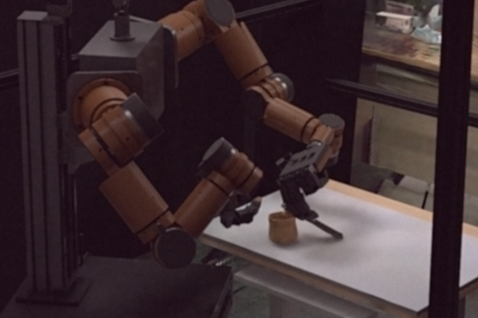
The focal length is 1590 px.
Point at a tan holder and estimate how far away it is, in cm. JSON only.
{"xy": [286, 227], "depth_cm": 446.7}
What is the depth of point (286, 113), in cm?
470.6
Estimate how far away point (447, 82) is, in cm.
275.7
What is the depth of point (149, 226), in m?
3.92
